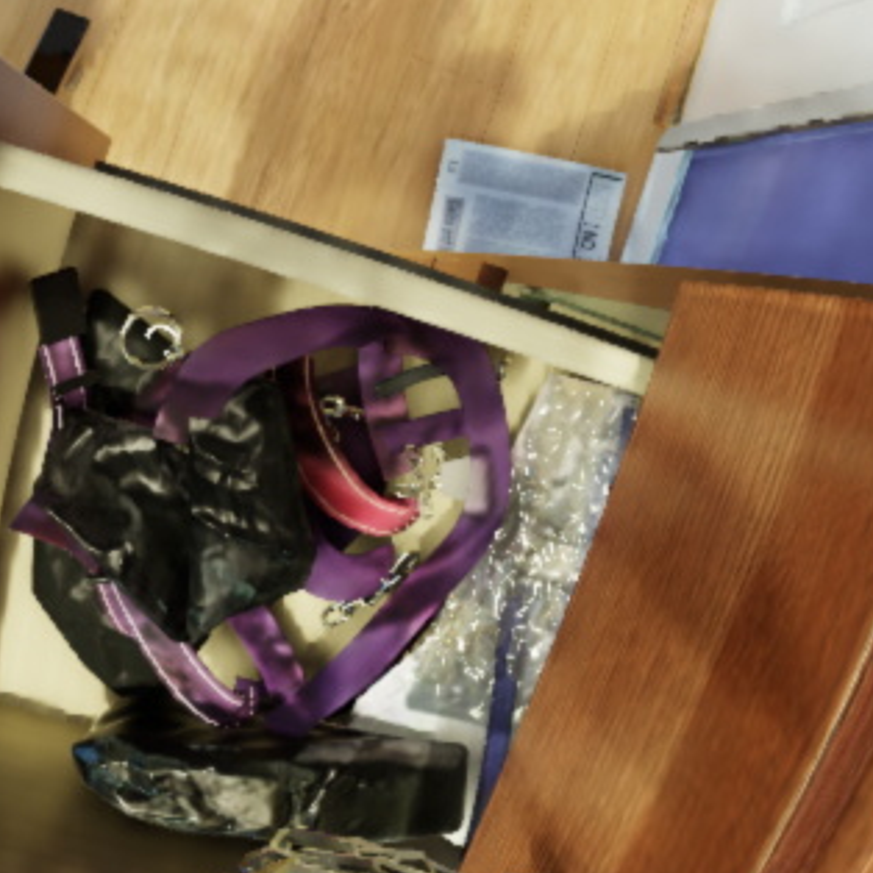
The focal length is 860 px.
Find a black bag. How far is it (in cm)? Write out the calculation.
Pixel: (254, 504)
Endpoints: (189, 508), (305, 508)
Size in pixels = 305 - 189 = 116 px
Actual size ≈ 5.0 cm
Distance from the camera = focal length × actual size / size in pixels = 860 × 5.0 / 116 = 37.1 cm
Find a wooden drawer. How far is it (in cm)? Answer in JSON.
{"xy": [665, 804], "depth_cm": 18.3}
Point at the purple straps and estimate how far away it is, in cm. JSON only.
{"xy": [215, 693], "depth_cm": 38.3}
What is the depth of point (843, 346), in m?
0.176
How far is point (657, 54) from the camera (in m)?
1.243
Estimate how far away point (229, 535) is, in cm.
35.4
